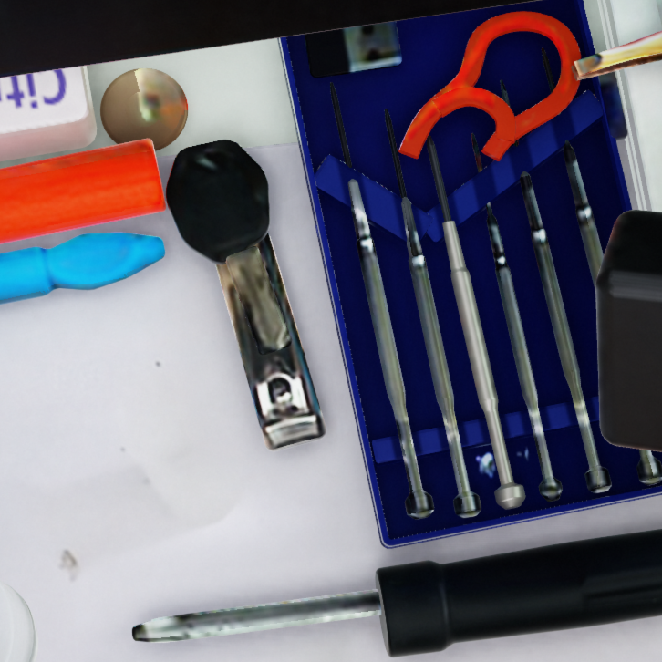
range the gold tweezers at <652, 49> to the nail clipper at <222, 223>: 101 mm
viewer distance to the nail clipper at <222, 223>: 417 mm
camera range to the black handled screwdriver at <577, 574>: 397 mm
